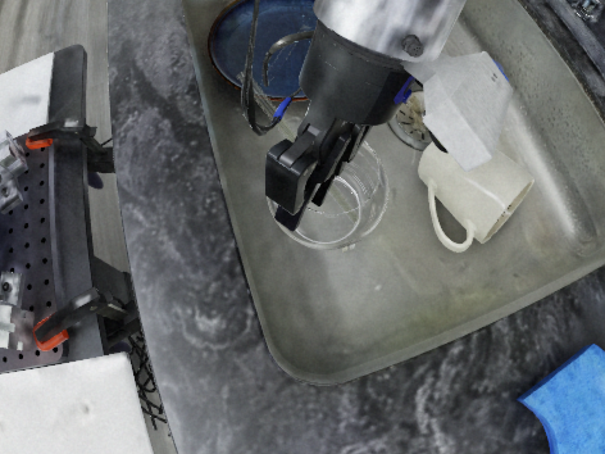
1. How far does the camera sit from the cream mug at (501, 186)? No need to be exact.
38 cm
2. Say the depth of the blue sponge at (588, 402). No need to be exact.
23 cm
3. Of the two, pixel (436, 426) and pixel (397, 50), which one is farther back?
Pixel (436, 426)
4. How much greater is the camera distance to pixel (360, 260) than to pixel (428, 432)? No need to be exact.
19 cm
5. Report the point-to-point distance between pixel (492, 51) and the blue sponge at (588, 402). No need to be exact.
47 cm
6. Report the depth value at pixel (492, 51). No need to be exact.
50 cm
